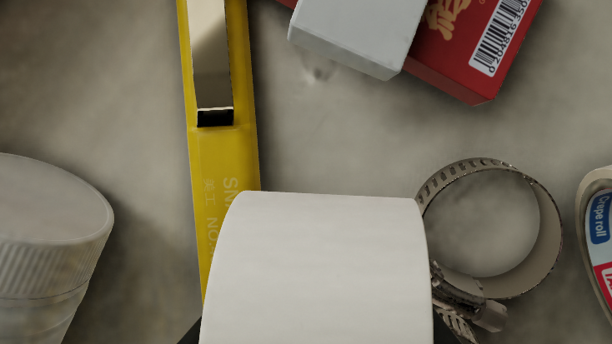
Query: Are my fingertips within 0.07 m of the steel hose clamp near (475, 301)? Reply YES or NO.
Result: YES
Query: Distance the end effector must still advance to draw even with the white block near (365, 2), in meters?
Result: 0.026 m
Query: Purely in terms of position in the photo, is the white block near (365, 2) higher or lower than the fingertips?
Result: higher
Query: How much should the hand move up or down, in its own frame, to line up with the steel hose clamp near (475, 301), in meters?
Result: down: 0.017 m
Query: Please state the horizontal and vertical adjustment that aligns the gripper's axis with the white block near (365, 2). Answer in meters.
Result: right: 0.009 m, up: 0.054 m
